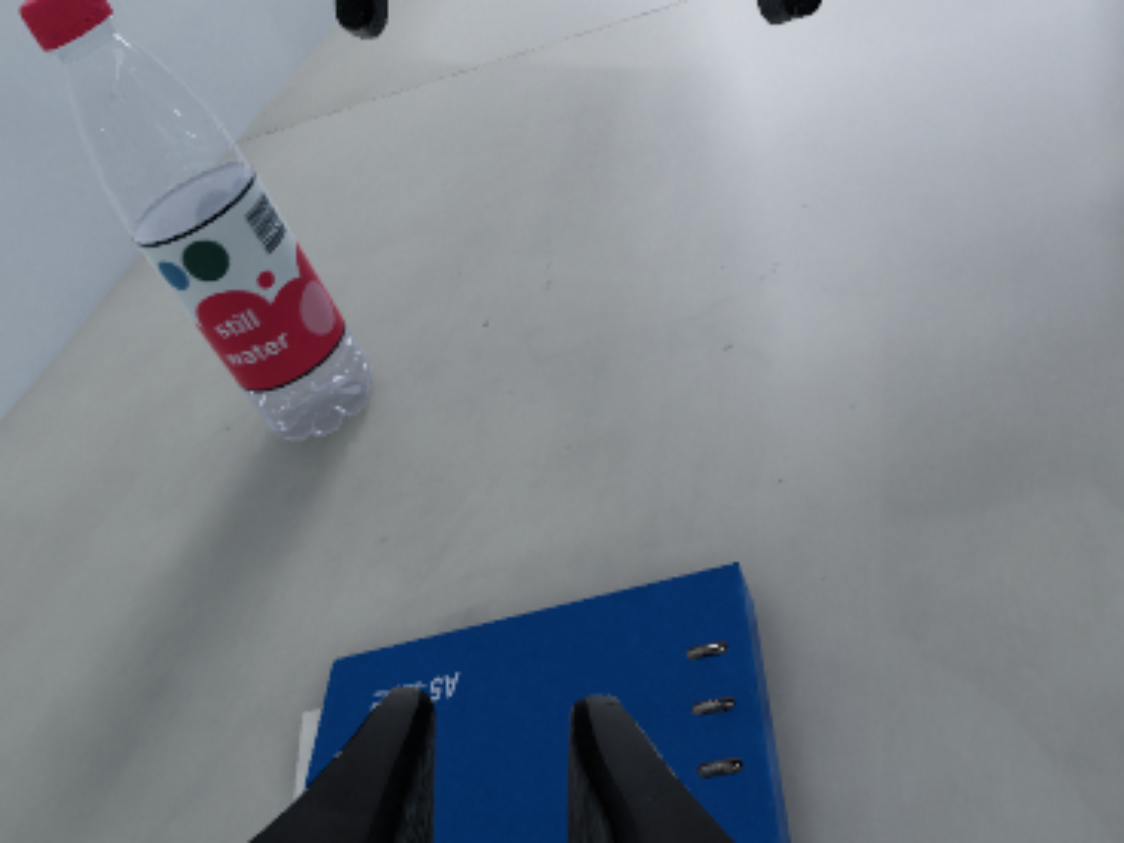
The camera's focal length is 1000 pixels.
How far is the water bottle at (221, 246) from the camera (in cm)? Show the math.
Actual span ≈ 20.3 cm
Opposite edges: (81, 36), (340, 424)
Span in pixels = sqrt((340 - 81)^2 + (424 - 36)^2) = 467 px
Depth = focal length * actual span / span in pixels = 1000 * 20.3 / 467 = 43.5 cm
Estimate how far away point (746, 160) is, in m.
0.534
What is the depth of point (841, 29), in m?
0.601
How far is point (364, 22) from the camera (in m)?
0.165
